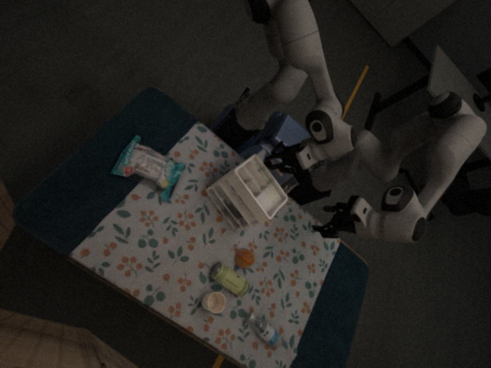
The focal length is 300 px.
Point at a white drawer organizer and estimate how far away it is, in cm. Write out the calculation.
Location: (269, 197)
Endpoints: (236, 166), (273, 216)
Span in the image = sqrt((273 - 236)^2 + (216 - 166)^2) = 62 px
True span ≈ 21.9 cm
Depth = focal length * true span / span in the image = 300 * 21.9 / 62 = 106.0 cm
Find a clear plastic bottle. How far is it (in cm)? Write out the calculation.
Location: (268, 330)
Endpoints: (254, 321), (281, 345)
Span in the image = sqrt((281 - 254)^2 + (345 - 321)^2) = 36 px
True span ≈ 14.1 cm
Depth = focal length * true span / span in the image = 300 * 14.1 / 36 = 117.5 cm
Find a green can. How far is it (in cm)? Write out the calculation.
Location: (240, 283)
Endpoints: (213, 267), (247, 291)
Span in the image = sqrt((247 - 213)^2 + (291 - 267)^2) = 42 px
True span ≈ 15.4 cm
Depth = focal length * true span / span in the image = 300 * 15.4 / 42 = 110.0 cm
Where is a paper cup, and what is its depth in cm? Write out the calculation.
Location: (217, 304)
Endpoints: (201, 302), (225, 302)
Span in the image = 225 - 201 = 24 px
True span ≈ 8.8 cm
Depth = focal length * true span / span in the image = 300 * 8.8 / 24 = 110.0 cm
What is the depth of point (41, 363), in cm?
69.5
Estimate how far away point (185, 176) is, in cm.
120.6
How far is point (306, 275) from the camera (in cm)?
136.6
